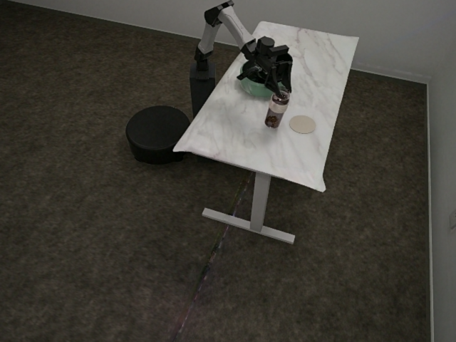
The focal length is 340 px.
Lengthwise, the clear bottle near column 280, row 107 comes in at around 0.20 m.
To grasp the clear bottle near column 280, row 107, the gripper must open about 0.08 m.
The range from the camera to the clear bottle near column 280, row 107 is 1.48 m.
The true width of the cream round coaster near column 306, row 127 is 0.13 m.
